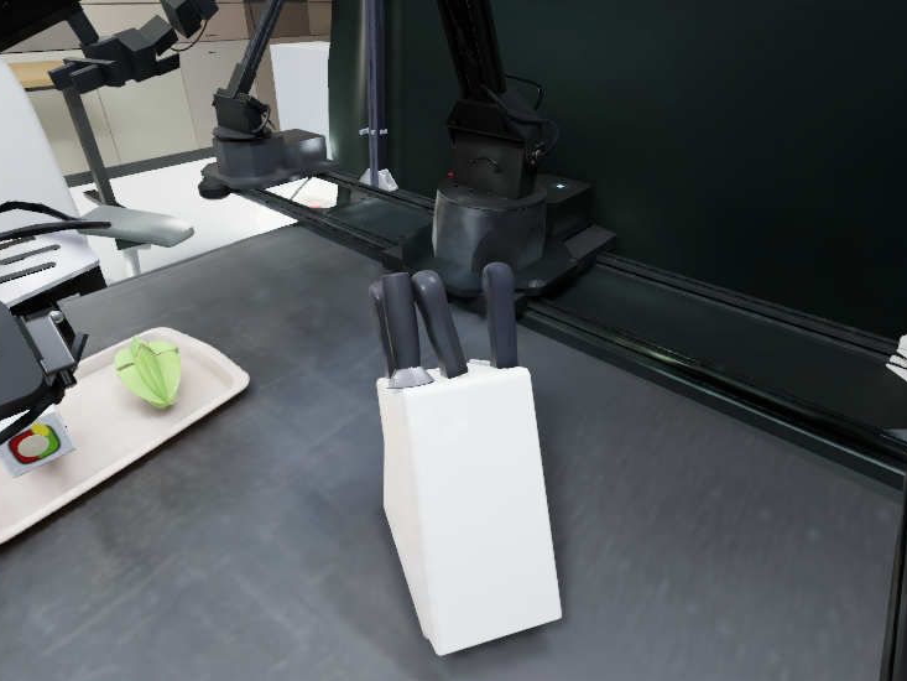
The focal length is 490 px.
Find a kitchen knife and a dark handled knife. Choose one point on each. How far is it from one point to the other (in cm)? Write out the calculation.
Kitchen knife: pixel (453, 360), depth ≈ 24.6 cm
Dark handled knife: pixel (491, 284), depth ≈ 25.1 cm
Difference across the image ≈ 4.4 cm
Depth difference = 25.1 - 24.6 = 0.5 cm
Distance = sqrt(difference across the image^2 + depth difference^2) = sqrt(4.4^2 + 0.5^2) = 4.4 cm
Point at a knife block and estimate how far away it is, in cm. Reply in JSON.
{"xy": [470, 443], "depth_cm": 24.1}
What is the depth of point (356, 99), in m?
0.90
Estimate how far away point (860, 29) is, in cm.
40.4
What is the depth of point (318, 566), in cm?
30.6
